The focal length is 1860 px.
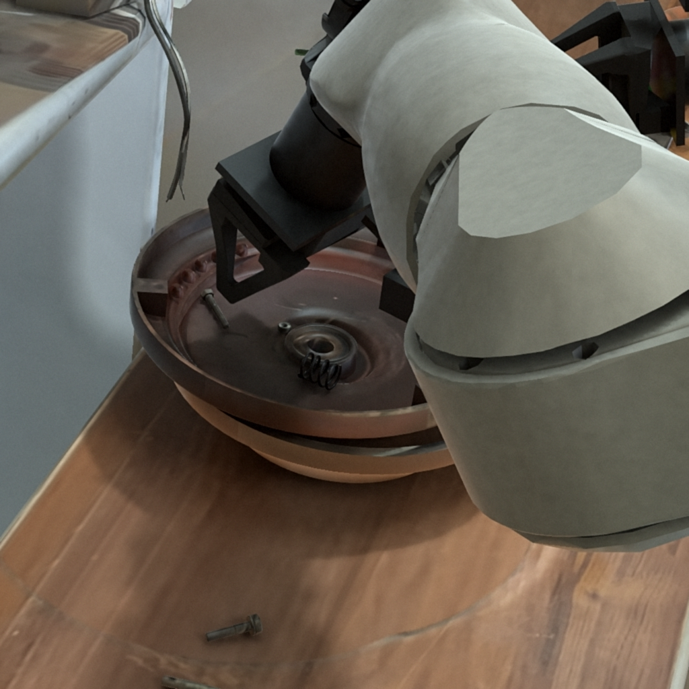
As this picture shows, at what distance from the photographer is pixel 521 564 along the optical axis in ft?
3.449

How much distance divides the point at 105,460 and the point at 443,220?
538mm

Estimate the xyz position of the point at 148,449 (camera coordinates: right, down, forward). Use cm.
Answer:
(-11.6, 6.2, 109.3)

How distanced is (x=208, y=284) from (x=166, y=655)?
0.924 ft

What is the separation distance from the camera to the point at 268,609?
3.264 feet

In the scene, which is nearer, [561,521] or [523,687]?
[561,521]

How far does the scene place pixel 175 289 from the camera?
1126mm

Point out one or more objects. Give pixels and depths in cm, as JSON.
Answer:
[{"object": "black coil spring", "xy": [328, 383], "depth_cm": 108.6}, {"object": "screw", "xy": [251, 621], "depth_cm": 97.0}, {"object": "cable", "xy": [171, 192], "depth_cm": 108.5}]

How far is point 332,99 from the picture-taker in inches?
32.60

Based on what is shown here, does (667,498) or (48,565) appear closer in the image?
(667,498)

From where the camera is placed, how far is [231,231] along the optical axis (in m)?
1.069

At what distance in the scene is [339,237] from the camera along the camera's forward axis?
1.064 metres

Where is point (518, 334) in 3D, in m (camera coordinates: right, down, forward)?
(0.049, -0.003, 0.518)

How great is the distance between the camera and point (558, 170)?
55.4 cm

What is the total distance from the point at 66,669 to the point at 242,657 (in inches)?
3.57

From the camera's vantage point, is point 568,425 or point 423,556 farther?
point 423,556

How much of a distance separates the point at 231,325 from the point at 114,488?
135 mm

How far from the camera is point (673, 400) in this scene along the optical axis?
508 mm
